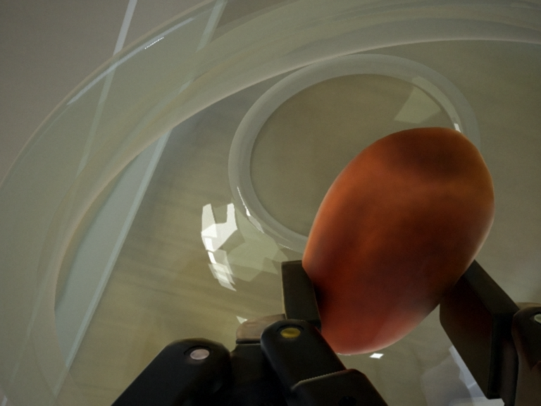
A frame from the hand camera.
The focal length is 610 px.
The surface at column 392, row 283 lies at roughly 0.14 metres from the camera.
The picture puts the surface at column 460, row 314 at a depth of 0.15 metres.
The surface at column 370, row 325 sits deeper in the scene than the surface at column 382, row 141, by 0.03 metres.
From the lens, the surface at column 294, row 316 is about 0.14 metres away.
